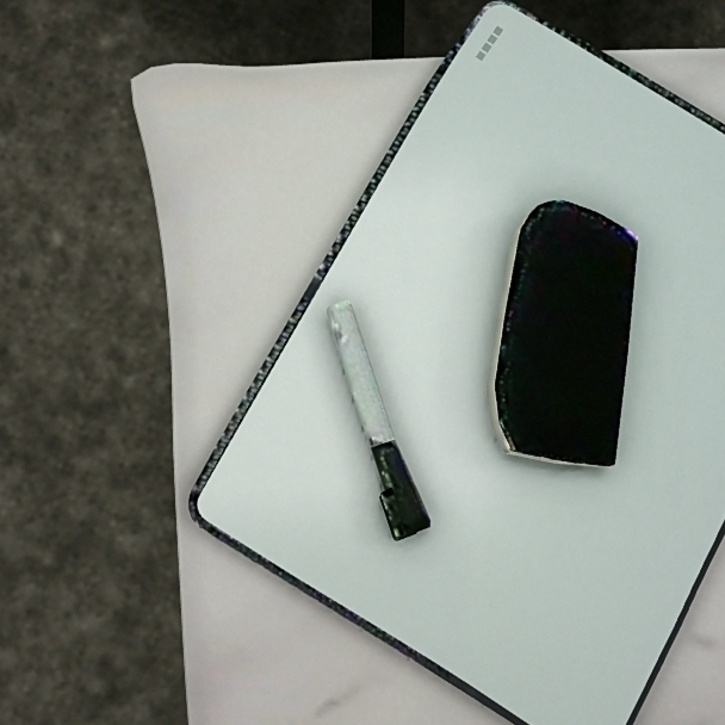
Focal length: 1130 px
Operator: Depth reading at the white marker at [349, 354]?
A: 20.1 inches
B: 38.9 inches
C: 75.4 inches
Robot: A
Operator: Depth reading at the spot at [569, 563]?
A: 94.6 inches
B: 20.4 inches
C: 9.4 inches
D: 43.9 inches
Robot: B
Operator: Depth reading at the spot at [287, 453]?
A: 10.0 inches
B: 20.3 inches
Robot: B
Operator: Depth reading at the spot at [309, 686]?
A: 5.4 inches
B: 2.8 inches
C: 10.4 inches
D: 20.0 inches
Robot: D
